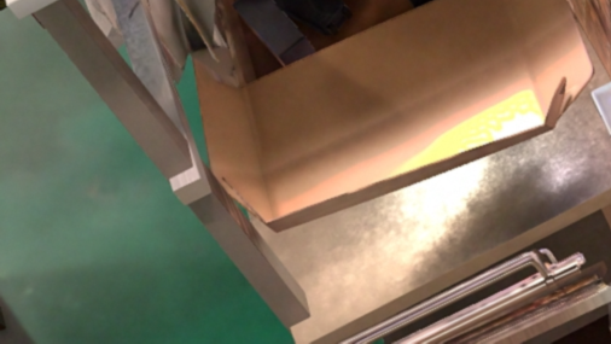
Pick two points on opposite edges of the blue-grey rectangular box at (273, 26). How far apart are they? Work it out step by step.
True span ≈ 4.7 cm
Endpoints: (260, 39), (287, 15)
Span in the image = √((287 - 260)² + (39 - 15)²) = 36 px
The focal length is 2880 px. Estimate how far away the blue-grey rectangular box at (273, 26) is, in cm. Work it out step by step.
Depth = focal length × true span / span in the image = 2880 × 4.7 / 36 = 376.0 cm
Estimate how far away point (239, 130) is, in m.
3.587
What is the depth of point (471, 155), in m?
3.419
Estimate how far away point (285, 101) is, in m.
3.617
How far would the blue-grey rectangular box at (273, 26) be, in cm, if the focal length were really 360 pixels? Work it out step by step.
Depth = focal length × true span / span in the image = 360 × 4.7 / 36 = 47.0 cm
